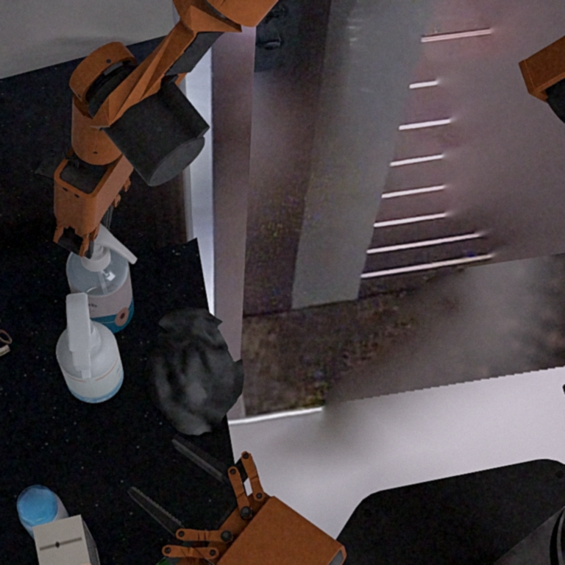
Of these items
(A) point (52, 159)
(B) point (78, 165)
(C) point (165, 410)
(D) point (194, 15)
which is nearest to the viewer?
(D) point (194, 15)

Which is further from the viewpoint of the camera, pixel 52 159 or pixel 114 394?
pixel 114 394

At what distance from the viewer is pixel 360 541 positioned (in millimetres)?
1825

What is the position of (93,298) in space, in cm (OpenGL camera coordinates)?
(-19.7, -1.6, -125.2)

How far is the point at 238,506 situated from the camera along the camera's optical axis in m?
1.097

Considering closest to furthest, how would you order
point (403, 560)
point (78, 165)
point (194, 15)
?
point (194, 15) → point (78, 165) → point (403, 560)

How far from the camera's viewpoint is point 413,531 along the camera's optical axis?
1.835 metres

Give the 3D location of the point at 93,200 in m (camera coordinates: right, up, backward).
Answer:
(-0.158, 0.068, -1.002)

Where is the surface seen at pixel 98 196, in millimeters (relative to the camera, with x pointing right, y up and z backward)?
(-154, 72, -1006)

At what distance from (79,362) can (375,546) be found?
791mm

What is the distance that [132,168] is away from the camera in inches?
42.79

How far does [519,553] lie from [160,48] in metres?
0.828

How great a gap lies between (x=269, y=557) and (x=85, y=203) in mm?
350

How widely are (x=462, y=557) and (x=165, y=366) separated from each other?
683mm

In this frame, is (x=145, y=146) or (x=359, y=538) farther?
(x=359, y=538)

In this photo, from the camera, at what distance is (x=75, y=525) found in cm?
115.3

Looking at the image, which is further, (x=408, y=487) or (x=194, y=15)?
(x=408, y=487)

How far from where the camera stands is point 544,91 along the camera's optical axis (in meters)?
1.032

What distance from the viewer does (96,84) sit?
0.872 m

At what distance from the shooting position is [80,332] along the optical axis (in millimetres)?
1199

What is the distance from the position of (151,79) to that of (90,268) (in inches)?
16.32

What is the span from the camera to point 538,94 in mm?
1025

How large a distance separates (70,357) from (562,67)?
58.8 cm
